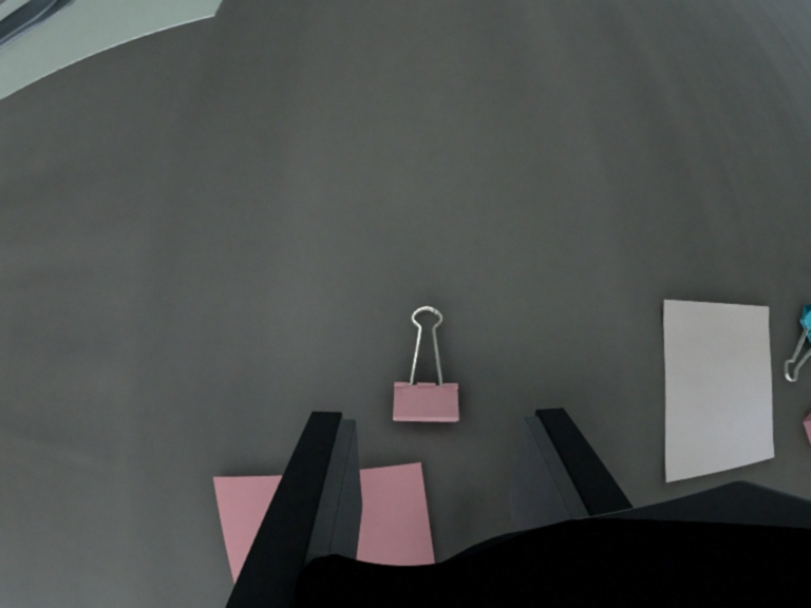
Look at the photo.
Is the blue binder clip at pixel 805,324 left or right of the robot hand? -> right
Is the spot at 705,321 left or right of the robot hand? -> right
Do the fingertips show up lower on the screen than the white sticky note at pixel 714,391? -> yes
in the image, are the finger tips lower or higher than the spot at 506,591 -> higher
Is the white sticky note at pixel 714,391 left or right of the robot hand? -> right
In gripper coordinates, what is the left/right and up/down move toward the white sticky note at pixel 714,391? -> 12.2 cm to the right, 1.3 cm down
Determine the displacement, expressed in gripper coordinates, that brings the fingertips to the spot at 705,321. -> 11.9 cm to the right, 1.4 cm up, 5.6 cm forward
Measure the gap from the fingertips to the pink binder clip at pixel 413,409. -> about 3.8 cm
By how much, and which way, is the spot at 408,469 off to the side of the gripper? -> 0.7 cm to the left
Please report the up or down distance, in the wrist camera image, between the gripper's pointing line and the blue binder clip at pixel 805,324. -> 1.2 cm up
